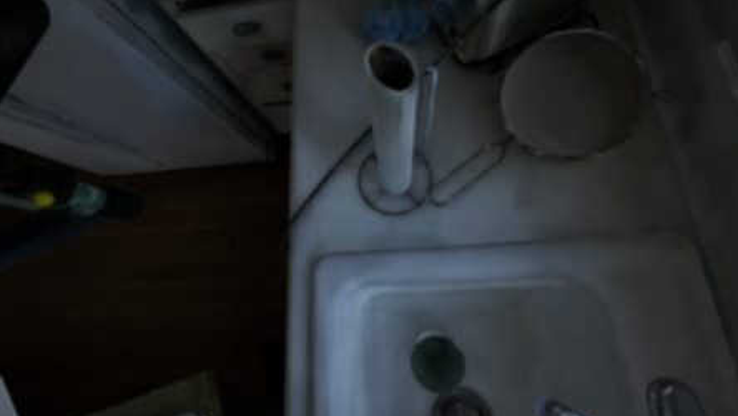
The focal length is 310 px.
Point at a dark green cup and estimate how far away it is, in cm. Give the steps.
Location: (432, 368)
Edges: (418, 382), (456, 344)
Size in pixels = √((456 − 418)² + (382 − 344)²) = 54 px
Real size ≈ 9.8 cm
Distance from the camera = focal length × real size / size in pixels = 310 × 9.8 / 54 = 56.3 cm
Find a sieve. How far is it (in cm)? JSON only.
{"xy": [599, 97], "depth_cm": 48.8}
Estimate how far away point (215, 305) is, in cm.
146.0
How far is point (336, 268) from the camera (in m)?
0.49
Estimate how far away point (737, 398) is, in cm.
38.0
